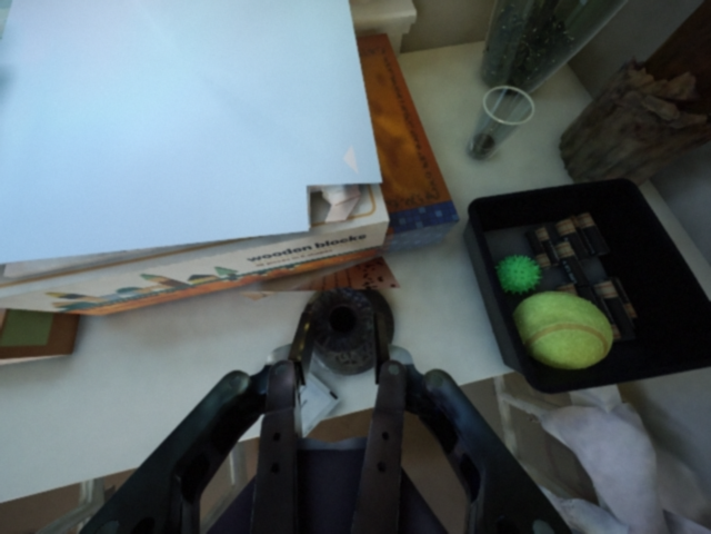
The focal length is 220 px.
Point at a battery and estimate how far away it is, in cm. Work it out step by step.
Location: (586, 227)
Opposite edges: (580, 213), (601, 254)
Size in pixels = sqrt((601 - 580)^2 + (254 - 213)^2) = 46 px
True size ≈ 4.9 cm
Depth = focal length * true size / size in pixels = 220 * 4.9 / 46 = 23.4 cm
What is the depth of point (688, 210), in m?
0.256
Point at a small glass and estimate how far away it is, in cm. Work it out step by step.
Location: (496, 110)
Opposite edges: (480, 107), (510, 137)
Size in pixels = sqrt((510 - 480)^2 + (137 - 107)^2) = 42 px
True size ≈ 4.7 cm
Depth = focal length * true size / size in pixels = 220 * 4.7 / 42 = 24.6 cm
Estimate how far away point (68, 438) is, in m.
0.203
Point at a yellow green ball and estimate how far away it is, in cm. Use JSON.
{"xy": [566, 323], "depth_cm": 17.1}
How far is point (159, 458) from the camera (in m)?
0.076
